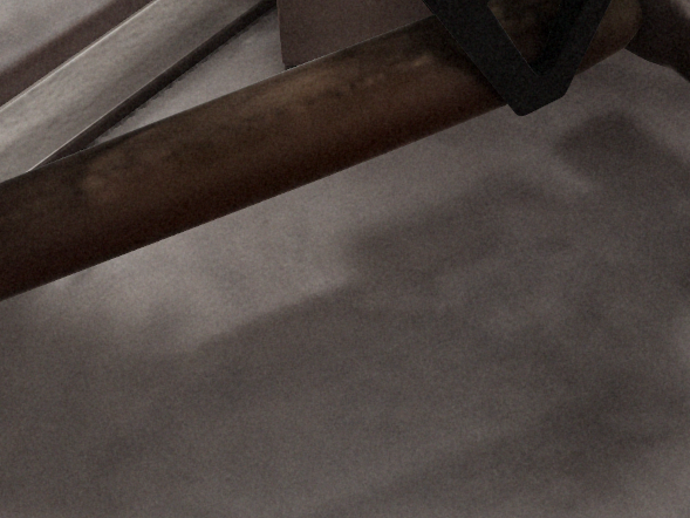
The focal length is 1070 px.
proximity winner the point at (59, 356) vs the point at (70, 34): the point at (59, 356)
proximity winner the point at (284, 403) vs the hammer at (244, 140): the hammer at (244, 140)
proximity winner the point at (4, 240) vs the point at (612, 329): the point at (4, 240)
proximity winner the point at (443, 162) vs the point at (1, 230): the point at (1, 230)
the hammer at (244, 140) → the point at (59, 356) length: 10.7 centimeters
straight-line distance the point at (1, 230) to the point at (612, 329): 17.4 centimeters
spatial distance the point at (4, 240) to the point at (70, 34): 20.5 centimeters
